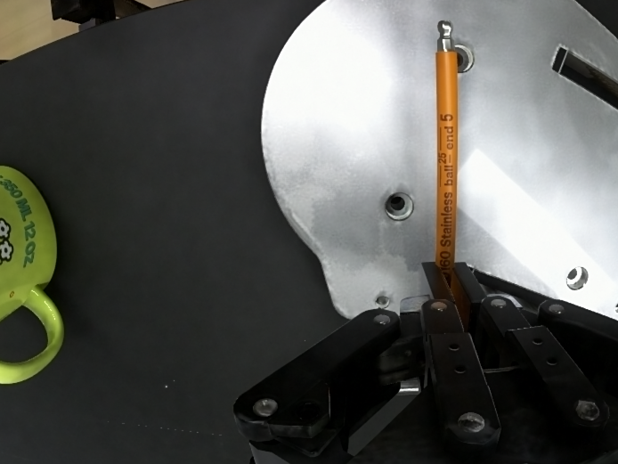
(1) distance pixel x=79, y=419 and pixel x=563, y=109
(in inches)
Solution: 14.2 in
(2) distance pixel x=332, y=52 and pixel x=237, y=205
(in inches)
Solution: 3.4 in
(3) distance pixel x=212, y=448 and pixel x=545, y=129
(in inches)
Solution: 10.9 in
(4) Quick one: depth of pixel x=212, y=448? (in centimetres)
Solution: 26.4 cm
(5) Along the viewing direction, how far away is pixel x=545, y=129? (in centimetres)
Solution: 16.8 cm
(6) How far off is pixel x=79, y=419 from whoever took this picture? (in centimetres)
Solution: 27.1 cm
